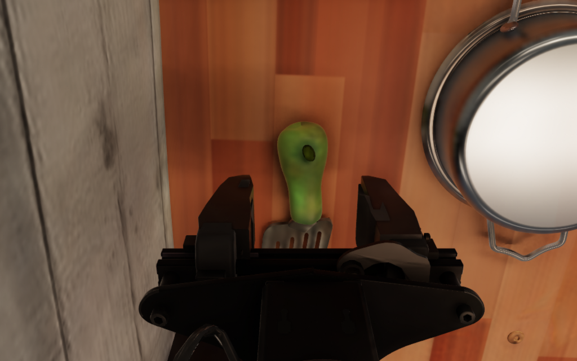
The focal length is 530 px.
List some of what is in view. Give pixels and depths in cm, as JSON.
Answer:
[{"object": "green handled utensil", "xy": [309, 159], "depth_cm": 21.5}]

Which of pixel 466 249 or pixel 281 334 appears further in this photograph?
pixel 466 249

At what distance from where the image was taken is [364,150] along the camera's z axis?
240mm

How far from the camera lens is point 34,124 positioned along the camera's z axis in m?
0.113

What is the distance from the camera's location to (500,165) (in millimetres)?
208

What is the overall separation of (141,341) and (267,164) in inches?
3.63

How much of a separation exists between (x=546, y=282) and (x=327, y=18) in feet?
0.571

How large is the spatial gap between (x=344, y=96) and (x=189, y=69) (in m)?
0.067

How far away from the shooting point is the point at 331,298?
0.470 feet

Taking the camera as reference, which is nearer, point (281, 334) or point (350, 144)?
point (281, 334)

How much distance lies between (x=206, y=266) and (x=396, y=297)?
5.8 cm

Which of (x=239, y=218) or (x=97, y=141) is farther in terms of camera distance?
(x=239, y=218)

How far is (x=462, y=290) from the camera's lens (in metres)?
0.153

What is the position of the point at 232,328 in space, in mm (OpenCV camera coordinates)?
(-17, 44, 158)

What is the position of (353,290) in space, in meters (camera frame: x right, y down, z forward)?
(0.018, 0.030, 0.146)

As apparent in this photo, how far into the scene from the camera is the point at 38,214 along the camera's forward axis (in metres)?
0.117

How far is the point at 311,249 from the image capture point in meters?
0.177

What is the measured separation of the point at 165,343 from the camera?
250 millimetres
